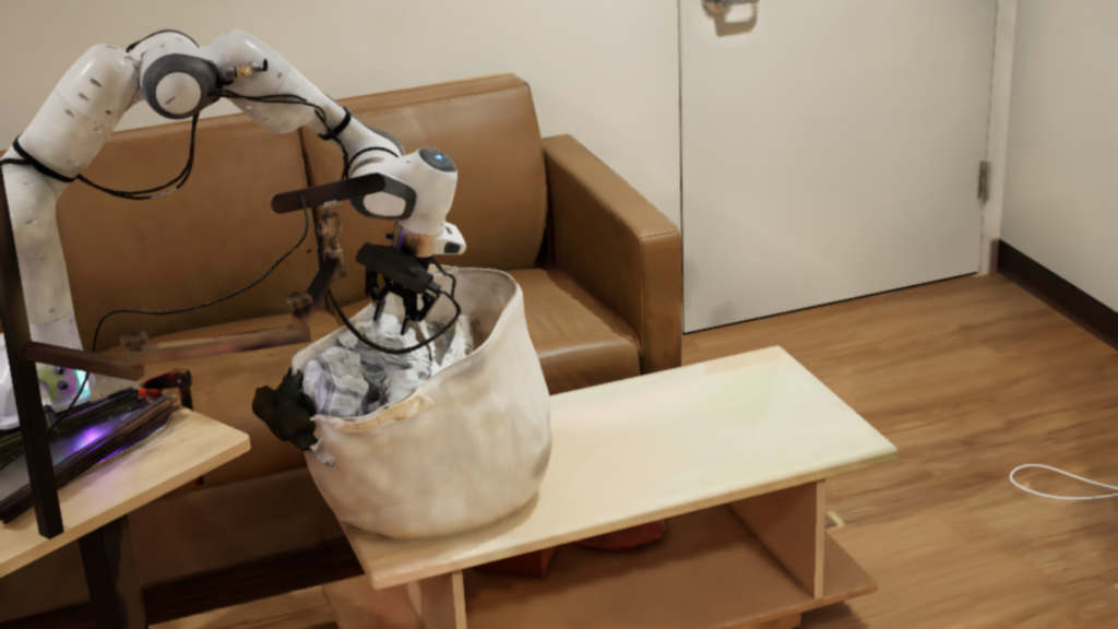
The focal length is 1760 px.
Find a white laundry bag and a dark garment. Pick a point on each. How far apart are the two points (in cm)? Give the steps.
White laundry bag: at (474, 430), depth ≈ 306.6 cm
Dark garment: at (276, 414), depth ≈ 301.7 cm
Difference in the image plane ≈ 33.9 cm
Depth difference = 306.6 − 301.7 = 4.9 cm
Total distance = √(difference in the image plane² + depth difference²) = √(33.9² + 4.9²) = 34.3 cm
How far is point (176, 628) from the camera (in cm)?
372.0
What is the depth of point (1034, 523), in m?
3.94
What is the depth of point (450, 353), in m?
3.20
